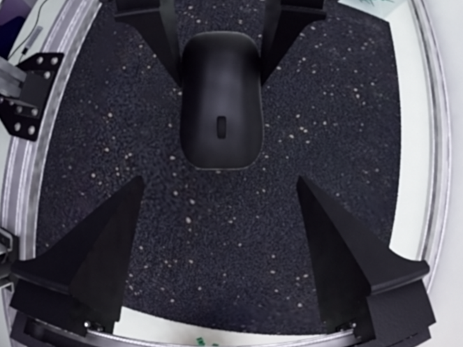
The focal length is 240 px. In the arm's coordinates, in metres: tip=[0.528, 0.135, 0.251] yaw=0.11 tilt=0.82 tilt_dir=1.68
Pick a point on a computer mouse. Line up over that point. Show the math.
Computer mouse: pixel (235, 130)
Spot straight below the gripper: (221, 182)
Offset right in the picture ≈ 0.011 m
Offset up in the picture ≈ 0.036 m
Picture right, in the arm's axes = (cos(yaw), sin(yaw)) = (cos(0.11), sin(0.11)) = (0.994, 0.110)
Picture up, in the arm's axes = (-sin(yaw), cos(yaw)) = (-0.110, 0.994)
Move = offset right × picture right + offset up × picture up = 0.011 × (0.994, 0.110) + 0.036 × (-0.110, 0.994) = (0.007, 0.037) m
New position = tip + move = (0.528, 0.135) + (0.007, 0.037) = (0.535, 0.172) m
Length of the move = √(0.007² + 0.037²) = 0.038 m
Lined up already (within 0.02 m)? 0.038 ≥ 0.02, so no
